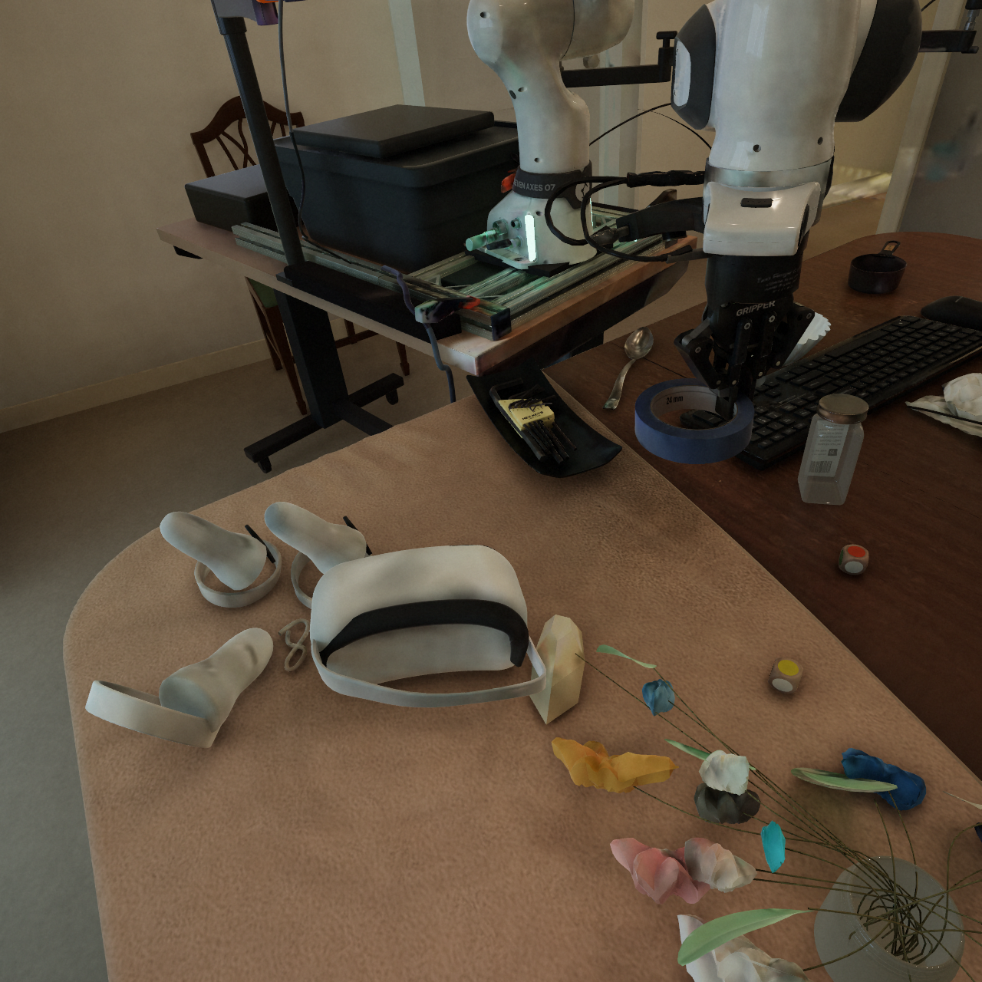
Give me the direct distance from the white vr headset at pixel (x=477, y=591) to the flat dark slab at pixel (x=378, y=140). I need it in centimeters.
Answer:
93.0
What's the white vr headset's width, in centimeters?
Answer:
16.9
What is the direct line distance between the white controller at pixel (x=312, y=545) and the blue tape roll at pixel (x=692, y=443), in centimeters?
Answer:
35.0
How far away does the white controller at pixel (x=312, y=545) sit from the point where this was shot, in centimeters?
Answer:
57.1
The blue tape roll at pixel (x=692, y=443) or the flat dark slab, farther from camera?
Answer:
flat dark slab
